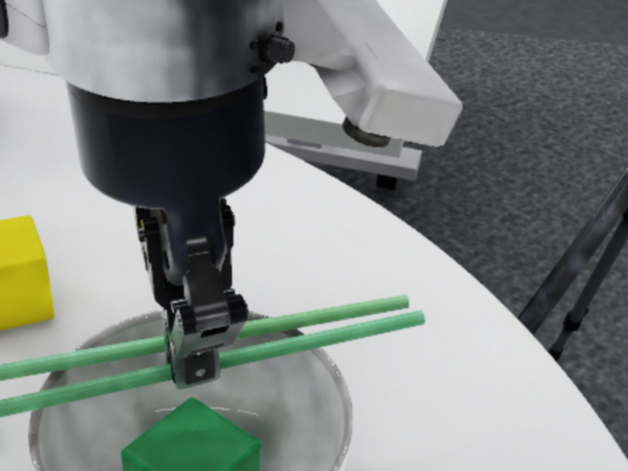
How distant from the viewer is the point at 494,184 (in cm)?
210.9

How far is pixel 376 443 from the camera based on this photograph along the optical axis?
60.7 cm

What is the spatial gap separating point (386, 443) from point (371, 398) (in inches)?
1.44

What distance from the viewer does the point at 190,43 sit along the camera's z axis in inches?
14.12

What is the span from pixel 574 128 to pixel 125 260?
1754 millimetres

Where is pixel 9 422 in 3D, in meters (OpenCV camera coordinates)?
(-0.171, 0.106, 0.613)

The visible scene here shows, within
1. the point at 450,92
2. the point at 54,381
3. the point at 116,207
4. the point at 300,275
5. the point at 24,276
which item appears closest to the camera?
the point at 450,92

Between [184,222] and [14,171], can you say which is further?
[14,171]

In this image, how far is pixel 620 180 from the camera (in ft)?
2.944

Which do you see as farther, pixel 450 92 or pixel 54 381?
pixel 54 381

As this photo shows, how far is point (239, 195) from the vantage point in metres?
0.794

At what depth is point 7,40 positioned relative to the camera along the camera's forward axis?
397mm

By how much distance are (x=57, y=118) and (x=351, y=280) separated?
0.301 metres

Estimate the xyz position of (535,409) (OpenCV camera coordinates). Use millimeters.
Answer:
(138, 109, 632)

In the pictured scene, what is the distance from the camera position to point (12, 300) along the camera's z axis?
0.658 metres

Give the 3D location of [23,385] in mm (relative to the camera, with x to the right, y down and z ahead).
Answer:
(-169, 88, 635)

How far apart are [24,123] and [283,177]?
8.41 inches

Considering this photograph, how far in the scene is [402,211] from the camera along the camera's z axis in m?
2.021

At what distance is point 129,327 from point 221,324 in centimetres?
15.7

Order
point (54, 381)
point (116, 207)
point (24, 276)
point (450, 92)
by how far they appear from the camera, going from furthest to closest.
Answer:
point (116, 207)
point (24, 276)
point (54, 381)
point (450, 92)

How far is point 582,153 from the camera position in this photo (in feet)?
7.286

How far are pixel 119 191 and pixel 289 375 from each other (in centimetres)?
19.9
